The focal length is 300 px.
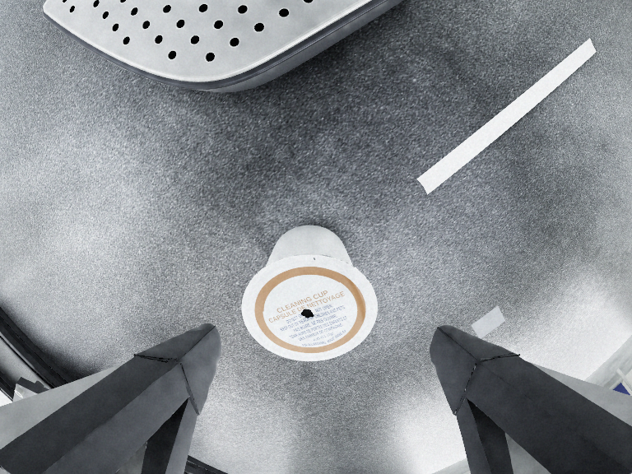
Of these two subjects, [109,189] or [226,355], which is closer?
[109,189]

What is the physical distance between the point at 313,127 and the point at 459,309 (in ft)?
0.44

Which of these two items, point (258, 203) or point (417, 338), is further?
point (417, 338)

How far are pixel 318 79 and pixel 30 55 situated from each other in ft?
0.56

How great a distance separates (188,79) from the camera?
0.09 meters

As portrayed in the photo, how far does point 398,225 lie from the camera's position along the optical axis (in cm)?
14.5

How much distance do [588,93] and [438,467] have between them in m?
0.41

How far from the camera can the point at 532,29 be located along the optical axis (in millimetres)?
102

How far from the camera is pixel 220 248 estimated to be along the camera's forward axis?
0.488ft

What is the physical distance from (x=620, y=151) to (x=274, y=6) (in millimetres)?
225

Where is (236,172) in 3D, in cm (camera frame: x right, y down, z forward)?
(-3.6, -2.9, 13.3)

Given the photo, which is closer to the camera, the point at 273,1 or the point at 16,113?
the point at 273,1

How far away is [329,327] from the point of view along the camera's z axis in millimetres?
114

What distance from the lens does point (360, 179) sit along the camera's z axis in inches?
5.34

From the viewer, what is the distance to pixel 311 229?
0.14 metres

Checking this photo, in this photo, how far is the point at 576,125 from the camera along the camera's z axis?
0.12 m

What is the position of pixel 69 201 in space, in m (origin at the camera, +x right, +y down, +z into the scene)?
(-0.142, -0.021, 0.134)

